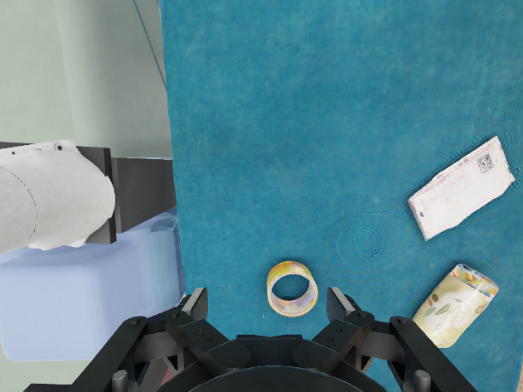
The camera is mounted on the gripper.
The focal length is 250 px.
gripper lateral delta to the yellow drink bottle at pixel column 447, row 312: 33.0 centimeters to the right
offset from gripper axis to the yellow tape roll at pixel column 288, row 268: 4.3 centimeters to the right, 6.2 centimeters down
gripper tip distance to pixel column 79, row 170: 38.0 centimeters
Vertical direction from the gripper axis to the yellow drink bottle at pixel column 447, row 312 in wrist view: down
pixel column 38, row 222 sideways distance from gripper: 28.2 centimeters to the left
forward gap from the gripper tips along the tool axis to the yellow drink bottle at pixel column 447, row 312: 25.3 centimeters
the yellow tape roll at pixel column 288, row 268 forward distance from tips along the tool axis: 26.2 centimeters
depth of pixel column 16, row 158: 33.8 centimeters
